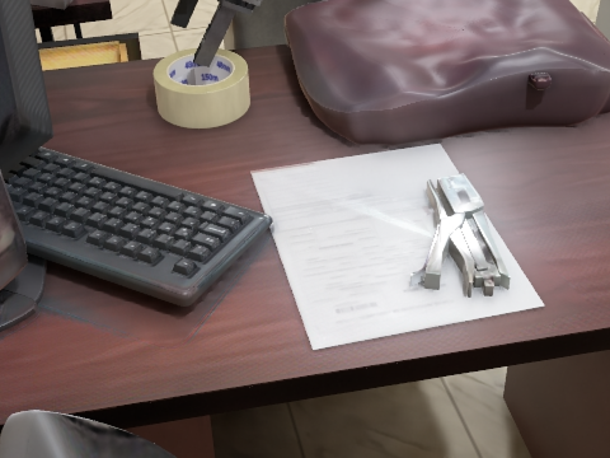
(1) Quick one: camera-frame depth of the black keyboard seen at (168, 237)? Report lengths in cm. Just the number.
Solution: 95.2
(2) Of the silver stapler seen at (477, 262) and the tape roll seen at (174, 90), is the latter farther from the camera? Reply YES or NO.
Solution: YES
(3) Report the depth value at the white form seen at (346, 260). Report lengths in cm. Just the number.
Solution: 97.2
